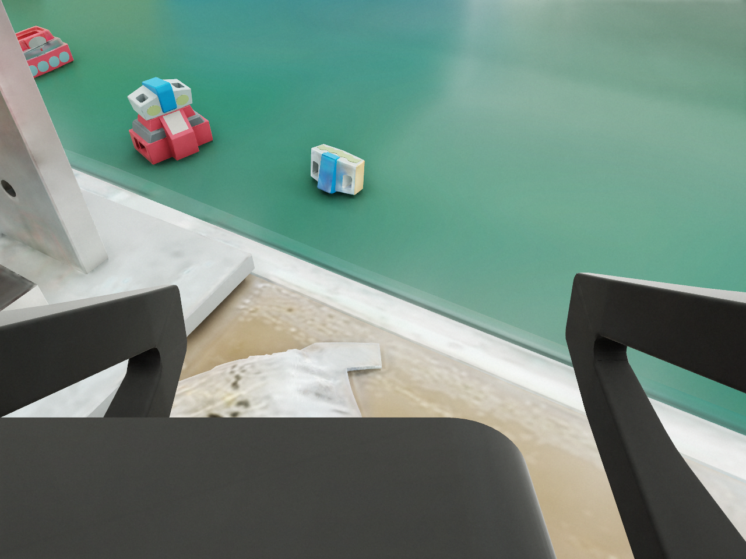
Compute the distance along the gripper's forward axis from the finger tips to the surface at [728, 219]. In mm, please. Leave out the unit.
241

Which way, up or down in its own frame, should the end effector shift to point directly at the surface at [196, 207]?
down

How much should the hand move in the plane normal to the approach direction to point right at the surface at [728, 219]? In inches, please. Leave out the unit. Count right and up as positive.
[8.4, -2.7]

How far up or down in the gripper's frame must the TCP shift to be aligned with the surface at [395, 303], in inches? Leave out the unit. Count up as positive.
-3.6

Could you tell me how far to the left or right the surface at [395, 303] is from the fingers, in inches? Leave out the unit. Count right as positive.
0.4

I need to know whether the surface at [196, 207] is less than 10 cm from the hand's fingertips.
No

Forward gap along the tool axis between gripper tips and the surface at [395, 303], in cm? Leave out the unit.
17.3

